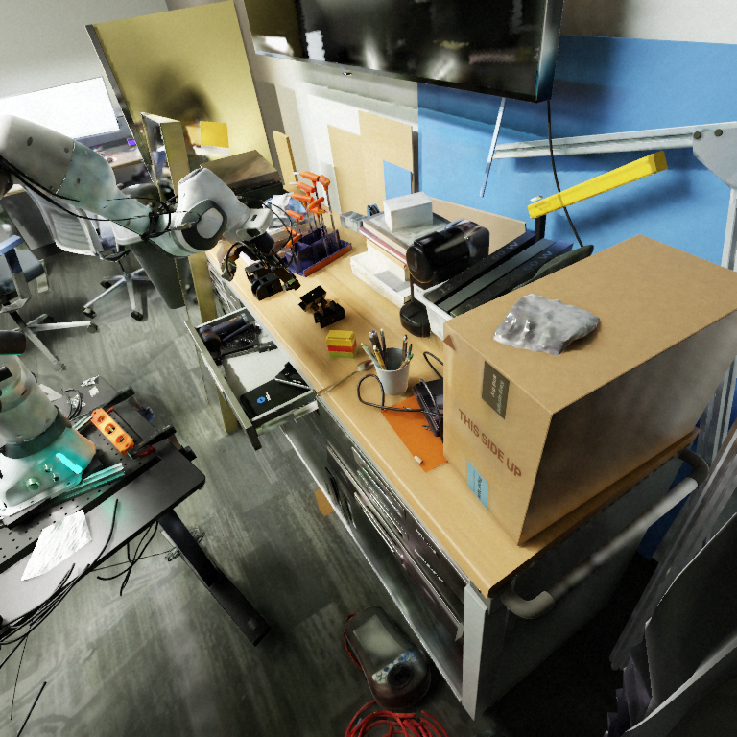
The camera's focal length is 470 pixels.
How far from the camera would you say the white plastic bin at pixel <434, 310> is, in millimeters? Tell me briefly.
About 1012 millimetres.
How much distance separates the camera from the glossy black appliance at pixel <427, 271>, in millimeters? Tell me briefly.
The depth is 1060 millimetres.
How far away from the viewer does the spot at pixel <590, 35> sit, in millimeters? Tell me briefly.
It's roughly 1040 millimetres from the lens.
